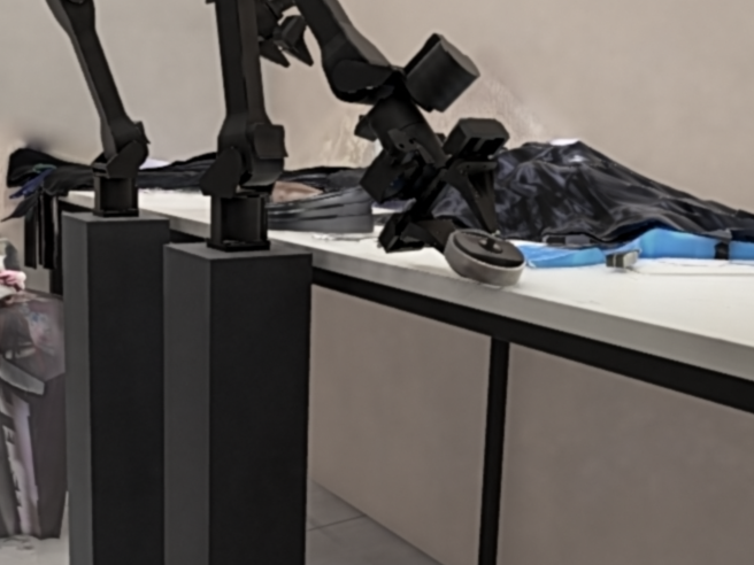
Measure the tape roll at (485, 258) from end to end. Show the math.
True span ~ 8.1 cm
Edge pixels: (445, 245), (522, 271)
Span in pixels = sqrt((522 - 445)**2 + (271 - 245)**2) = 81 px
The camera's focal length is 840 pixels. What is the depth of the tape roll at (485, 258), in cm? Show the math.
Depth = focal length * true span / span in pixels = 840 * 8.1 / 81 = 84.0 cm
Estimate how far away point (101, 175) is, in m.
1.42
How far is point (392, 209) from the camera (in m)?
1.74
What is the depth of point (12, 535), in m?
2.11
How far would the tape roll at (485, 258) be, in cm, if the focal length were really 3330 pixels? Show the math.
Depth = focal length * true span / span in pixels = 3330 * 8.1 / 81 = 333.0 cm
